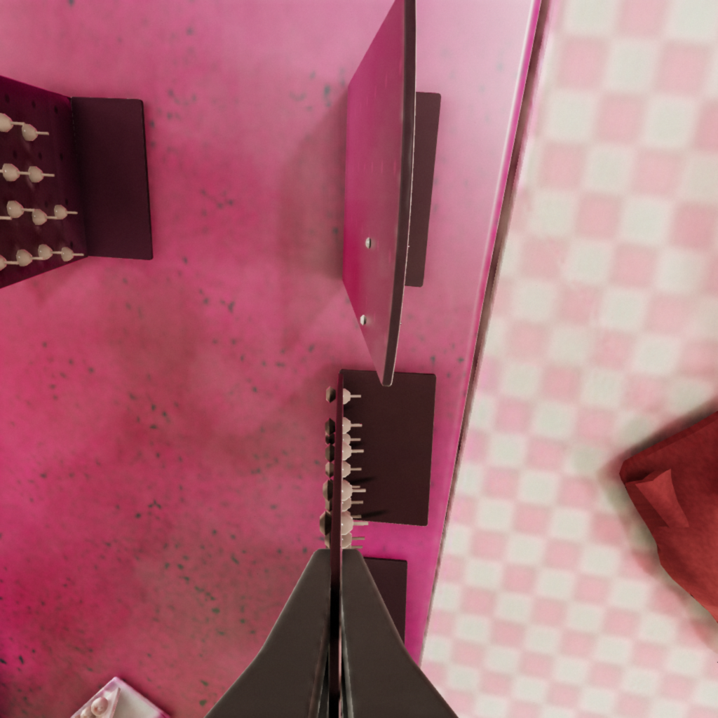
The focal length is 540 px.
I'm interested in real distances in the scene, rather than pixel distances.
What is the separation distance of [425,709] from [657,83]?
0.179 metres

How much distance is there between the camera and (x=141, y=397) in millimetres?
217

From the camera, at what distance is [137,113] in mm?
180

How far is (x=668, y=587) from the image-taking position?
217mm

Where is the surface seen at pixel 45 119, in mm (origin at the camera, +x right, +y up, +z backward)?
(-95, 73, -164)

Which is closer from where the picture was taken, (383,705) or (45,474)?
(383,705)

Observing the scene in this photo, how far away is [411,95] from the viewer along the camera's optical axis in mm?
77

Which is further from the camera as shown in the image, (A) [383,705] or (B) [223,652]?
(B) [223,652]

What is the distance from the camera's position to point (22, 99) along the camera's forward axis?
0.496 feet

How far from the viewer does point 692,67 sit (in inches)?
6.30

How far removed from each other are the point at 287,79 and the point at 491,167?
0.071m

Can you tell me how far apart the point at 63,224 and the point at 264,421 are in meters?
0.098

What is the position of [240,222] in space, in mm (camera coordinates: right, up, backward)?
(-41, 48, -190)

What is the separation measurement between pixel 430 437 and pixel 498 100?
10.9 cm

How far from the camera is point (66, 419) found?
8.81 inches

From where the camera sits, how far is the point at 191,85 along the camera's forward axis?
0.177 m

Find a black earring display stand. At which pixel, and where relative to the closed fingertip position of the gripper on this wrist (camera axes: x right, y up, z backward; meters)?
(393, 200), offset (0.010, 0.066, 0.019)

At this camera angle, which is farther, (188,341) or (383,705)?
(188,341)
